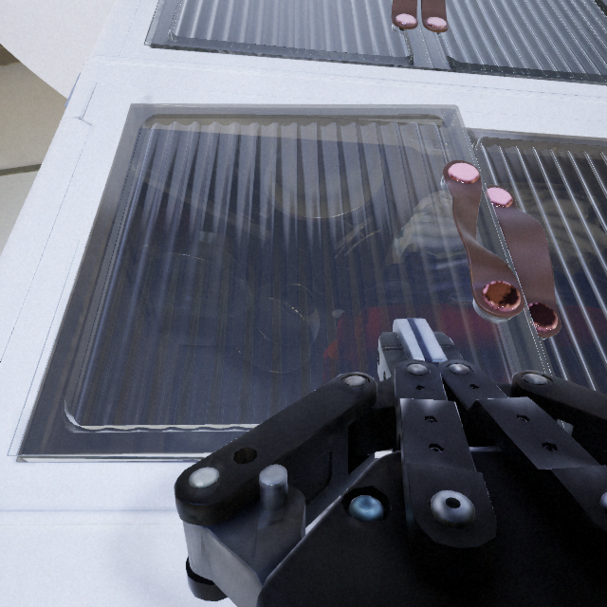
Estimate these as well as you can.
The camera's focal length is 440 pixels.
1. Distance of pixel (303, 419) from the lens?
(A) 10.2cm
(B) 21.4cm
(A)
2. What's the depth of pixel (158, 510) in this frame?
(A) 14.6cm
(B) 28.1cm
(A)
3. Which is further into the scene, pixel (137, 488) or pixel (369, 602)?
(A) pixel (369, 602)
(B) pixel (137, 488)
(B)
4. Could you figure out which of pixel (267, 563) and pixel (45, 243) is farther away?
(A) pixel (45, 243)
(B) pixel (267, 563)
(A)
